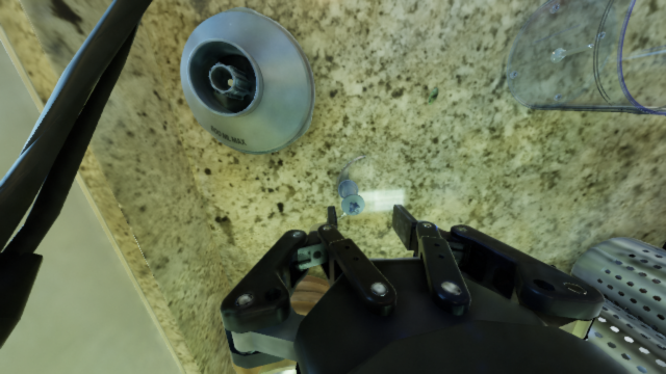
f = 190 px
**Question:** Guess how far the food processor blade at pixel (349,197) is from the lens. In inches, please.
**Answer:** 8.6

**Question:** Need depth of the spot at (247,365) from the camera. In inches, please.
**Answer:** 2.8

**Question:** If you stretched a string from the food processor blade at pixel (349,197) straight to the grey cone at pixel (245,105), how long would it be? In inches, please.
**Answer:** 5.6

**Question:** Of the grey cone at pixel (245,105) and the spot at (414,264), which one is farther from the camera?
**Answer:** grey cone at pixel (245,105)

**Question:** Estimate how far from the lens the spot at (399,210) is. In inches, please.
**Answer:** 6.0

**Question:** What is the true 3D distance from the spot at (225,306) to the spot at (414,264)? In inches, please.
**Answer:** 3.1

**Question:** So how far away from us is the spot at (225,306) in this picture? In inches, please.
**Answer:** 2.6

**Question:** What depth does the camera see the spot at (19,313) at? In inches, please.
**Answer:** 1.5

